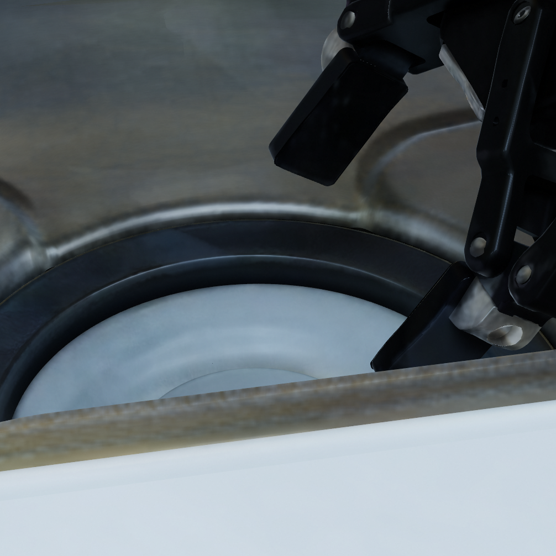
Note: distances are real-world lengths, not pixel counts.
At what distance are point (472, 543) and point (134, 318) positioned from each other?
37.9 centimetres

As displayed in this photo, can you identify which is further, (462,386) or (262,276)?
(262,276)

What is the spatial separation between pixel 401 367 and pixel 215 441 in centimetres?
21.5

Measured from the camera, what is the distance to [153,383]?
0.671 m

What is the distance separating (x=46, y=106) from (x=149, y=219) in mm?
62

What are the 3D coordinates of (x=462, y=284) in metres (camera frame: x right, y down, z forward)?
(0.044, 0.002, 0.528)

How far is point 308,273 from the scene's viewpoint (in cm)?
68.8

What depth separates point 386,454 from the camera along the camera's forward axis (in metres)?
0.319

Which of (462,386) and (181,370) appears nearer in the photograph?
(462,386)

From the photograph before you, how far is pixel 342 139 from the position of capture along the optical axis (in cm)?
61.1

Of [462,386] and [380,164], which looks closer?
[462,386]

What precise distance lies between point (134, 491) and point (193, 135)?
1.363 feet

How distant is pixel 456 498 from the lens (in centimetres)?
31.3

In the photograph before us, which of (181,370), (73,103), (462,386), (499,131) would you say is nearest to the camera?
(462,386)

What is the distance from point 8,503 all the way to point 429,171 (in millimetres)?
407

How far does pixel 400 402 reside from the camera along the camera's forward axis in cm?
33.5

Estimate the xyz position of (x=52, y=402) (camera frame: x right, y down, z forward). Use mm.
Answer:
(-66, 36, 650)

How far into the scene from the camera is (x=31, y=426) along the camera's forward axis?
33.3 cm

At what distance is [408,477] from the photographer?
0.316 m

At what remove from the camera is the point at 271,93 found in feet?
2.419

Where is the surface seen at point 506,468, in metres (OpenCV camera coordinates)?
(0.033, 0.027, 0.318)

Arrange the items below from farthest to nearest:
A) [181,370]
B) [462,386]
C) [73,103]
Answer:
1. [73,103]
2. [181,370]
3. [462,386]

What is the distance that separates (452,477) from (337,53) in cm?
29.8
